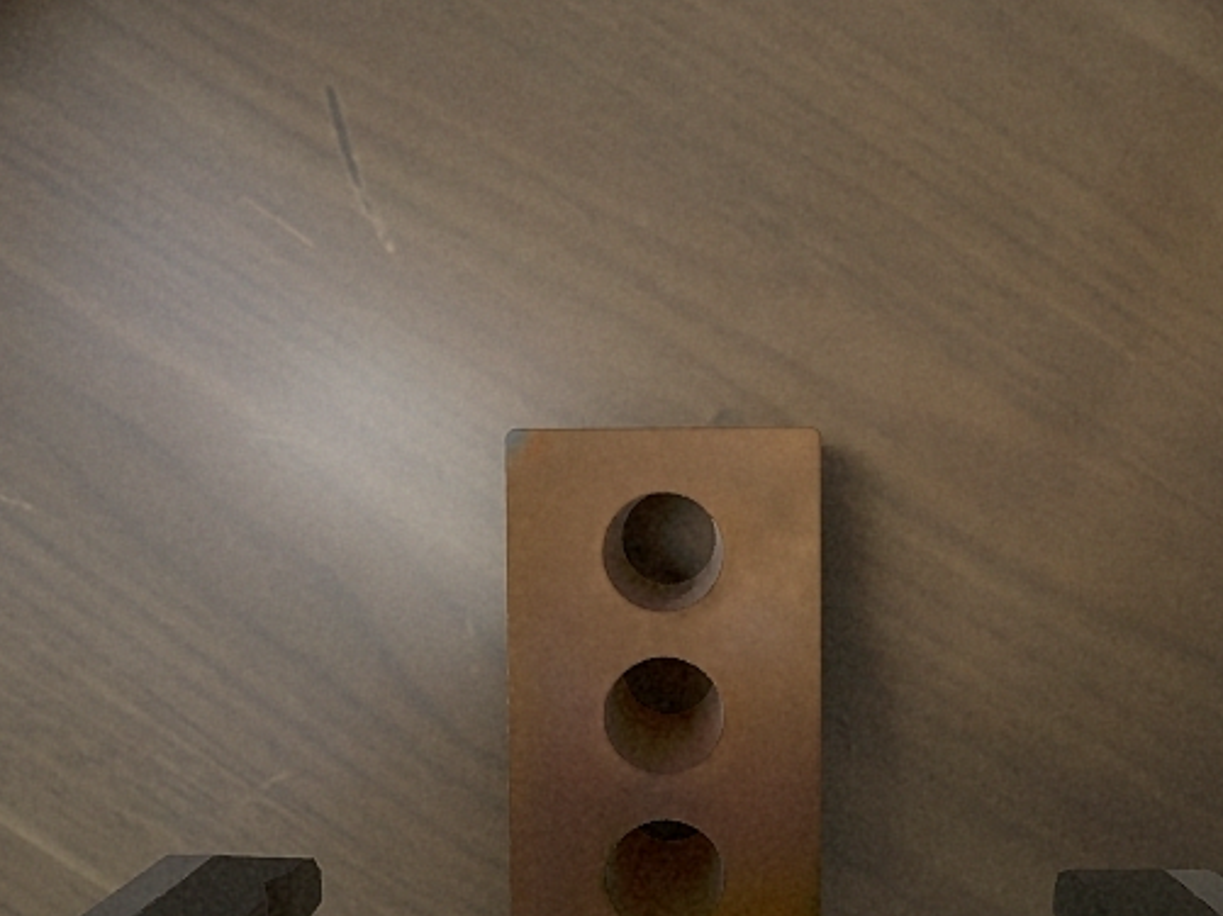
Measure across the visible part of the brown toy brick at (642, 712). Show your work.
Real span ≈ 5.4 cm
Endpoints: (509, 712), (820, 712)
Apparent span = 820 - 509 = 311 px
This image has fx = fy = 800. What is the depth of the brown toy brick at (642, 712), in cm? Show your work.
Distance from the camera = focal length × real span / apparent span = 800 × 5.4 / 311 = 13.9 cm
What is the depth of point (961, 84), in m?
0.173
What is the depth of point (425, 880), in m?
0.179
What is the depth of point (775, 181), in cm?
17.4
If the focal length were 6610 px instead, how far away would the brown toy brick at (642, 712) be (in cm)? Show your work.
Distance from the camera = focal length × real span / apparent span = 6610 × 5.4 / 311 = 114.8 cm
